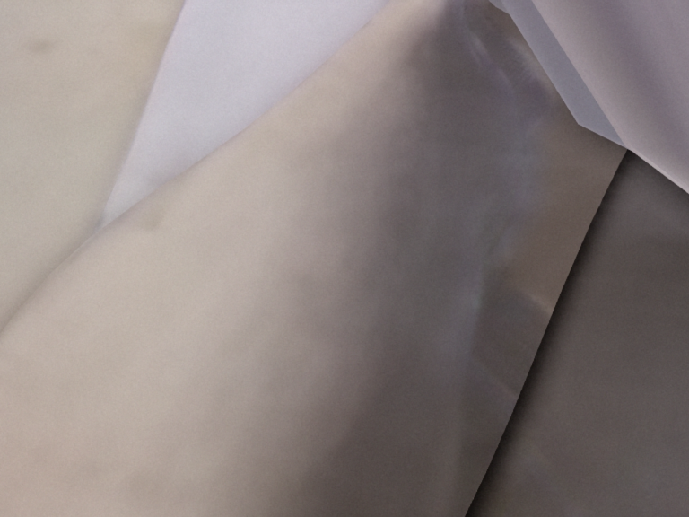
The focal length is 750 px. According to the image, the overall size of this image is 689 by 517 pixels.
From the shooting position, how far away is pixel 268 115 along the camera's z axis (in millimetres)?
165

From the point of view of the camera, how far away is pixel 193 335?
138mm

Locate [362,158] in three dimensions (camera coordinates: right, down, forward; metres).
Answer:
(0.004, -0.021, 0.157)

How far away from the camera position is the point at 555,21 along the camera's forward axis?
0.417ft

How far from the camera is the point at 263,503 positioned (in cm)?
11.7

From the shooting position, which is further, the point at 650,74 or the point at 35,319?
the point at 35,319

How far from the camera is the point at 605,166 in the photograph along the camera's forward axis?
15.2 centimetres

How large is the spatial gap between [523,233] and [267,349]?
54mm

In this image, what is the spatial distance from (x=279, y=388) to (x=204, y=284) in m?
0.027

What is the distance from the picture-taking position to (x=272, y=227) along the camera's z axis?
150mm

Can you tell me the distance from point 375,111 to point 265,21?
4.3 cm

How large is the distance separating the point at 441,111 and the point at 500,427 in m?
0.071

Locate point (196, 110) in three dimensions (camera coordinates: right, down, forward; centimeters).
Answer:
(-3.4, -3.4, 17.2)

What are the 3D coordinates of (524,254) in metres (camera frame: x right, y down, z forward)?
(0.034, -0.001, 0.143)

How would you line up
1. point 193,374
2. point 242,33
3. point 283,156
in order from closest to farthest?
point 193,374, point 283,156, point 242,33

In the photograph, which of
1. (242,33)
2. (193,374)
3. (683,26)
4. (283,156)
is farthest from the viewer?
(242,33)

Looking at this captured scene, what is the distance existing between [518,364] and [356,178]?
51mm

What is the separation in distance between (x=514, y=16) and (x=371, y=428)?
0.075 metres

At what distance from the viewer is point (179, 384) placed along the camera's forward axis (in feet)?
0.433

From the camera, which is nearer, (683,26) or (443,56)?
(683,26)

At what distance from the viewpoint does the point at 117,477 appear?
0.400ft

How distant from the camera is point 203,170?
0.159 meters

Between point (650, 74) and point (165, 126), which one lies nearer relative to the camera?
point (650, 74)
